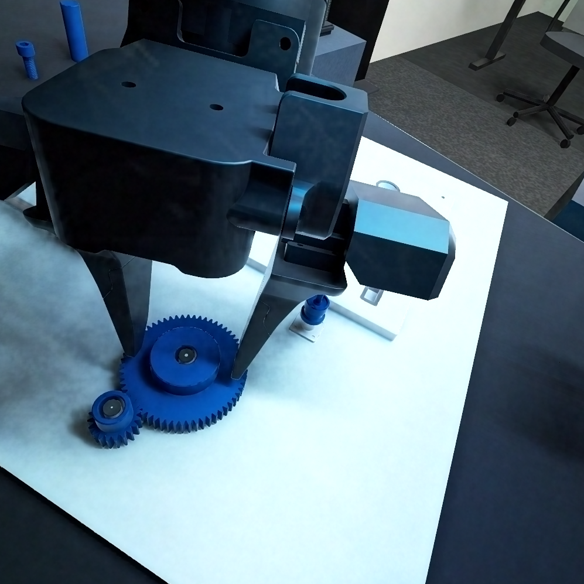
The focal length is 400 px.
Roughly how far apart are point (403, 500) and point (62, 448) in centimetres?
15.8

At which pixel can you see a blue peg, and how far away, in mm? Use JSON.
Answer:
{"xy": [75, 39], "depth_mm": 384}

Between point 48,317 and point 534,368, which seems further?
point 534,368

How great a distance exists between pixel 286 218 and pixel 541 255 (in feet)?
1.132

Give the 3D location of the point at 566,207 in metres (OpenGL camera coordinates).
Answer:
(0.297, 0.091, -0.435)

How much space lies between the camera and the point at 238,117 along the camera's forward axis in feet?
0.294

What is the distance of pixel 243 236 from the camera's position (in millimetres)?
92

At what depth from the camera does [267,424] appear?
0.202m

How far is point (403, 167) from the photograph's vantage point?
0.384 meters

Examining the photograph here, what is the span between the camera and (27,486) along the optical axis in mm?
171

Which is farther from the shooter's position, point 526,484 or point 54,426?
point 526,484

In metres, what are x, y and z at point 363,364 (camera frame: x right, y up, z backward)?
(0.042, -0.043, -0.236)

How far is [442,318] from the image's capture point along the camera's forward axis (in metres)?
0.271

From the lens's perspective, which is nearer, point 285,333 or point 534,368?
point 285,333

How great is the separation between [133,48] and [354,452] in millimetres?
189

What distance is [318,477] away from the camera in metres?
0.191

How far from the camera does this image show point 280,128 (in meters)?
0.082

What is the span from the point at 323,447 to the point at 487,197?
298mm
